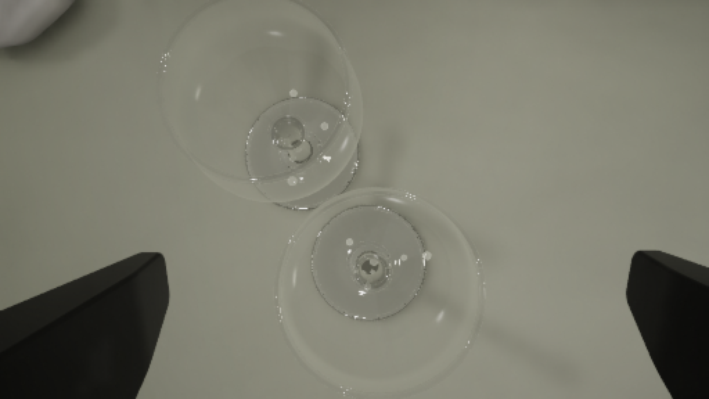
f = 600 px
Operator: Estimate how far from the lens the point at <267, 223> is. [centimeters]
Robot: 29.2 cm.
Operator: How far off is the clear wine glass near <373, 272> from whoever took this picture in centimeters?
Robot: 22.6 cm.
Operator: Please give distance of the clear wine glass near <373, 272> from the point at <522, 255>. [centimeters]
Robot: 9.9 cm.
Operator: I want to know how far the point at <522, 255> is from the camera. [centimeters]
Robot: 29.1 cm.
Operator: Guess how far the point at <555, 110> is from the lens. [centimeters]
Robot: 29.5 cm.
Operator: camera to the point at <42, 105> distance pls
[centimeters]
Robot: 29.6 cm.
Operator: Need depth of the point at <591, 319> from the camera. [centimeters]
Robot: 29.0 cm.
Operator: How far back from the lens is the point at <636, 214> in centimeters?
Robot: 29.2 cm.
